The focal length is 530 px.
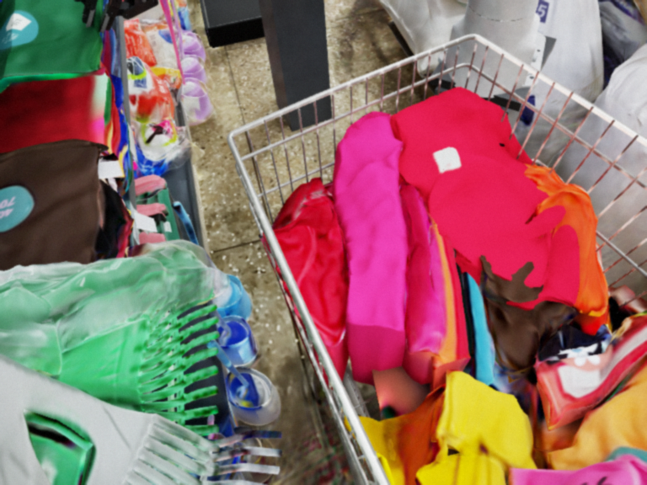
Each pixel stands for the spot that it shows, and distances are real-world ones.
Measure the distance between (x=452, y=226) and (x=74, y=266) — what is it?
1.438ft

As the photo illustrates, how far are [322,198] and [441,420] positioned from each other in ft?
1.07

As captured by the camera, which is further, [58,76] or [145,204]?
[145,204]

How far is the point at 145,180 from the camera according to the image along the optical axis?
130.5 cm

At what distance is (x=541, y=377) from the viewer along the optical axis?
1.901 feet

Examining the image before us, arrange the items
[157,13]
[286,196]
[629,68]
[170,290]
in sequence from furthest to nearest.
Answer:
1. [157,13]
2. [286,196]
3. [629,68]
4. [170,290]

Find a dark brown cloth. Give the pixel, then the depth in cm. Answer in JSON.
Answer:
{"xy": [519, 326], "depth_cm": 61.0}

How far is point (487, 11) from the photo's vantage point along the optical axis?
2.723 ft

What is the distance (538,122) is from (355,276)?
76.7 cm

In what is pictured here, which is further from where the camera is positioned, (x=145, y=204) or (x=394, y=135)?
(x=145, y=204)

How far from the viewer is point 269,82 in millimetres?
1830

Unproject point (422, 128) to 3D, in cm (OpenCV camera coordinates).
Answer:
(13.4, -15.5, 71.6)

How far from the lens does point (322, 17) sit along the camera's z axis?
1409mm

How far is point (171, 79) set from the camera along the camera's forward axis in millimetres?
1584

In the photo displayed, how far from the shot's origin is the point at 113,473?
0.44 meters

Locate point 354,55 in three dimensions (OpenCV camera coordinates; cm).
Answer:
(11.0, -66.9, 188.5)

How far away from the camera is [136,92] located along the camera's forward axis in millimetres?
1385

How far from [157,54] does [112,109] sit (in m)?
0.87
